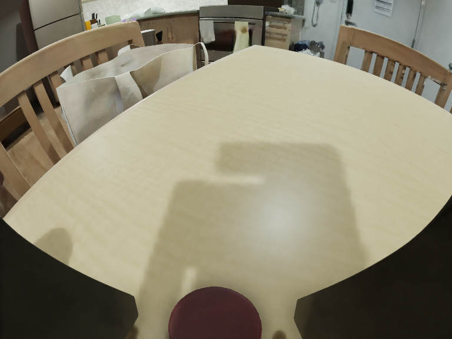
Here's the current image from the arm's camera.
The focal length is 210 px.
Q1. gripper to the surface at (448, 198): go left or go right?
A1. right

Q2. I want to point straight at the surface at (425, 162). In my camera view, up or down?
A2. up

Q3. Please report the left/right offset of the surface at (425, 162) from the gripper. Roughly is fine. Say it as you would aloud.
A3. right: twenty-three centimetres

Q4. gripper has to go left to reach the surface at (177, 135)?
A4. yes

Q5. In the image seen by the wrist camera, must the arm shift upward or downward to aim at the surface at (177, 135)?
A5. up

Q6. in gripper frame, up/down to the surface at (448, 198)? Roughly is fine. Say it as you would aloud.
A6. up: three centimetres

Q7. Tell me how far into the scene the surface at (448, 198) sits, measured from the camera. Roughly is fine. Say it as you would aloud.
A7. twelve centimetres

